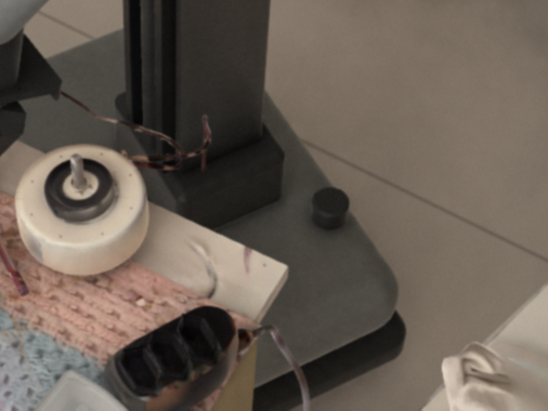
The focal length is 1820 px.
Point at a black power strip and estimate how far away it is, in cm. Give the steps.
Location: (198, 339)
Opposite edges: (154, 328), (197, 403)
Span in pixels = sqrt((197 - 154)^2 + (403 - 328)^2) = 86 px
Real span: about 5.7 cm
Distance = focal length * real span / span in pixels = 1820 * 5.7 / 86 = 120.6 cm
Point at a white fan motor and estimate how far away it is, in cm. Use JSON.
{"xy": [54, 197], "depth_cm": 122.5}
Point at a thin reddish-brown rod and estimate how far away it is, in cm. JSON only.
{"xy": [4, 254], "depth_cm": 123.8}
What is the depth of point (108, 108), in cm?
203.5
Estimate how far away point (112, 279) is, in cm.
125.9
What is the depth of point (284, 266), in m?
1.276
